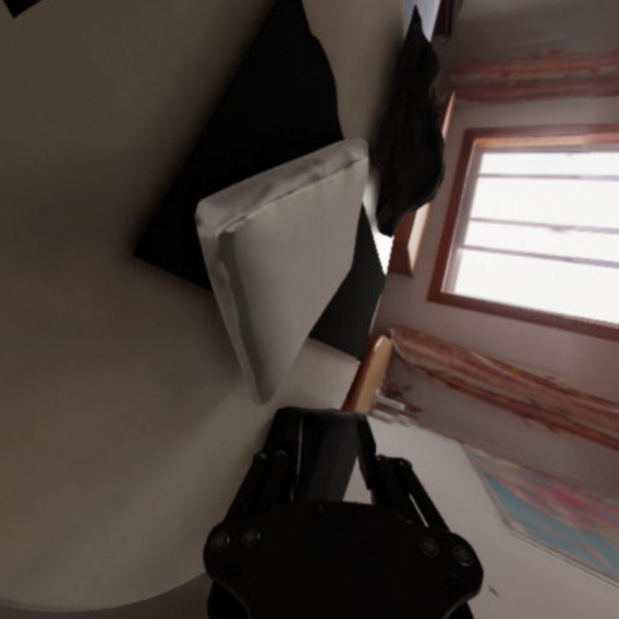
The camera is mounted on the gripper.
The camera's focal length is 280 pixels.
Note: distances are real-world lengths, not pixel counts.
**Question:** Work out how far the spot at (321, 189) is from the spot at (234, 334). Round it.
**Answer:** about 0.14 m

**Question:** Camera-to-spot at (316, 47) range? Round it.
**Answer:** about 0.21 m

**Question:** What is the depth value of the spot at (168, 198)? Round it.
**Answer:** about 0.14 m

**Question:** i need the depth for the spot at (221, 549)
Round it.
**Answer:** about 0.10 m

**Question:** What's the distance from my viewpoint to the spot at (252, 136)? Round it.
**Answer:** about 0.18 m

